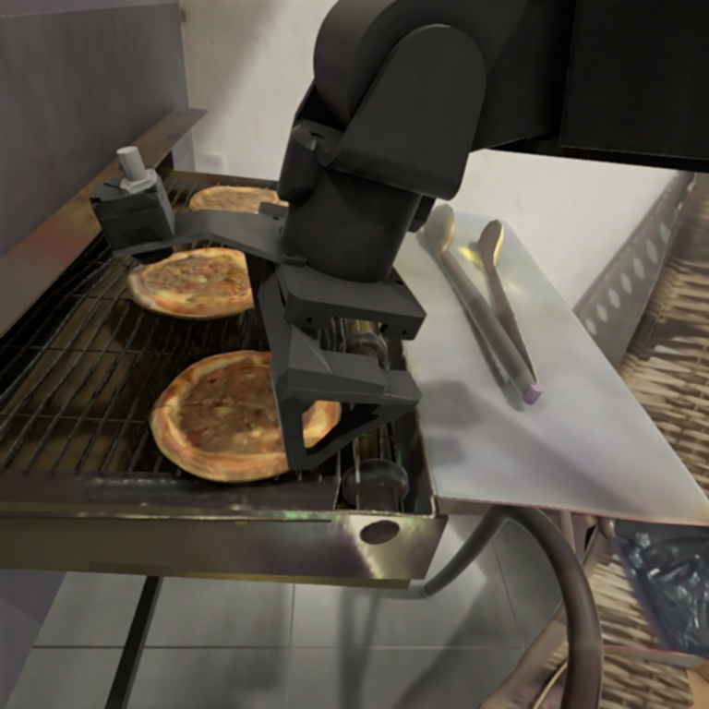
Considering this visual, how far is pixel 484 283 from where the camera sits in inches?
18.66

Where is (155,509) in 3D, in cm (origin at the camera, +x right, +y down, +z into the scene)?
(-9.9, 7.7, 23.2)

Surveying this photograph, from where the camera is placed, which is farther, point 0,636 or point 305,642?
point 305,642

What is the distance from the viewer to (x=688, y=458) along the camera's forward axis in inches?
29.77

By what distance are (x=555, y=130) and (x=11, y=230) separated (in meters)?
0.31

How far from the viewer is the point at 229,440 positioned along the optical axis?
0.26 meters

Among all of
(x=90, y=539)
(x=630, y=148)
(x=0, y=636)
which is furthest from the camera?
(x=0, y=636)

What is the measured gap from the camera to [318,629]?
99.1 cm

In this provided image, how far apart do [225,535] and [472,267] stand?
37.0 cm

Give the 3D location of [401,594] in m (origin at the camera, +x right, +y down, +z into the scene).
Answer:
(0.107, 0.551, 1.066)

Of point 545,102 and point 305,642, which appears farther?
point 305,642

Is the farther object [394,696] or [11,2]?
[394,696]

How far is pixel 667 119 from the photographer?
0.512ft

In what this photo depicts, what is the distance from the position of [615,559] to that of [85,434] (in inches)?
31.86

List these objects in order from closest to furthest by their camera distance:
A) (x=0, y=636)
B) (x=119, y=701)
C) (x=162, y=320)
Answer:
1. (x=0, y=636)
2. (x=162, y=320)
3. (x=119, y=701)

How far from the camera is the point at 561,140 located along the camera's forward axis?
0.18 meters

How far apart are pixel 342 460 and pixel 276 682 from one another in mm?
807

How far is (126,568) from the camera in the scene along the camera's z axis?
0.871 feet

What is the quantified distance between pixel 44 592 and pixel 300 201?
1.179 feet

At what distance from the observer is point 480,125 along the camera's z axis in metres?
0.18

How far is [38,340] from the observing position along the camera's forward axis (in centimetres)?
36.1

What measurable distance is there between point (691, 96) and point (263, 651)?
109.3cm

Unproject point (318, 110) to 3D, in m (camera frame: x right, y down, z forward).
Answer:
(-0.017, -0.113, 0.215)
